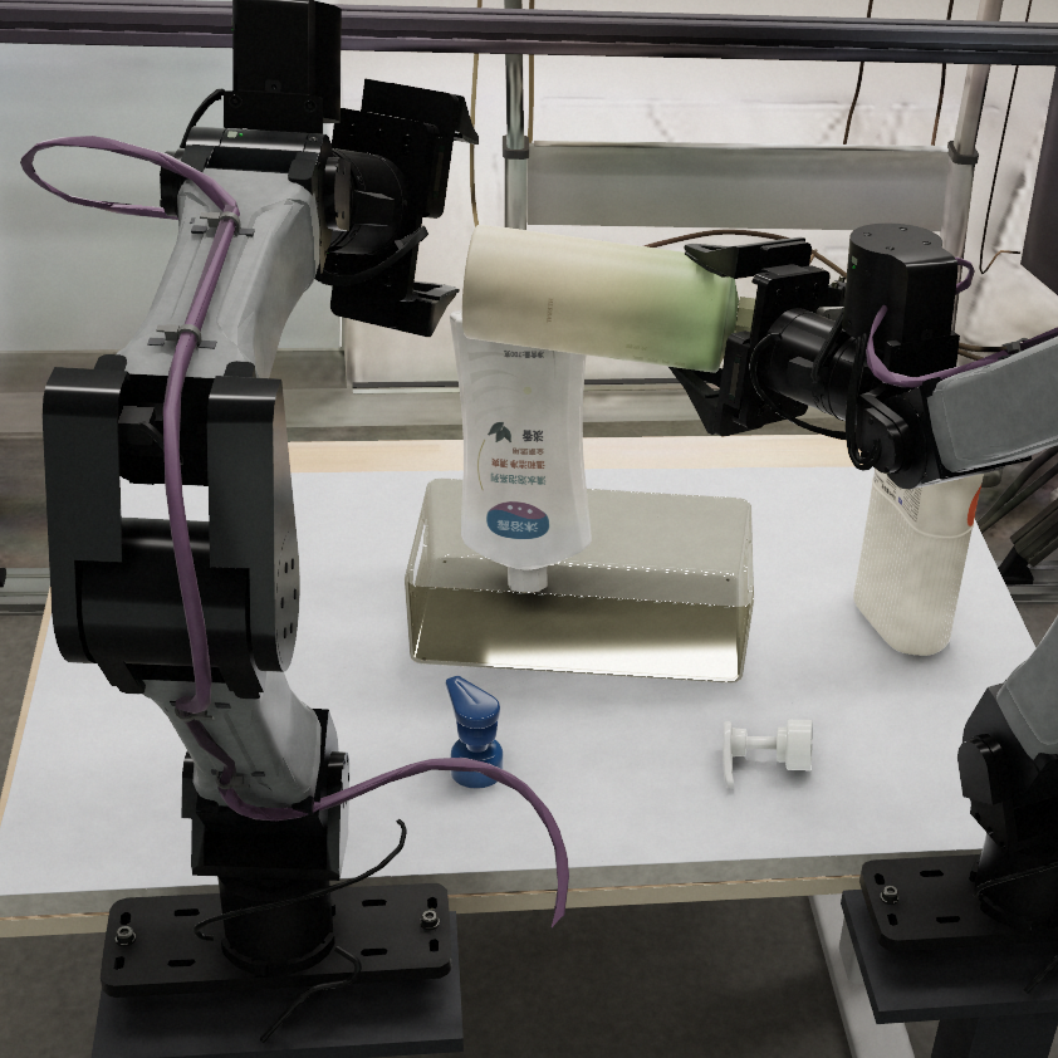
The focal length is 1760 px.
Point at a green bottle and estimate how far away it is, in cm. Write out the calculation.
Position in the image: (599, 314)
Endpoints: (600, 356), (615, 242)
Apparent size = sqrt((615 - 600)**2 + (356 - 242)**2) = 115 px
Actual size ~ 7.7 cm
Distance = focal length * actual size / apparent size = 1760 * 7.7 / 115 = 117.8 cm
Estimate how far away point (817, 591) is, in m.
1.443
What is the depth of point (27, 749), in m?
1.227
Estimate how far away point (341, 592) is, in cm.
139.6
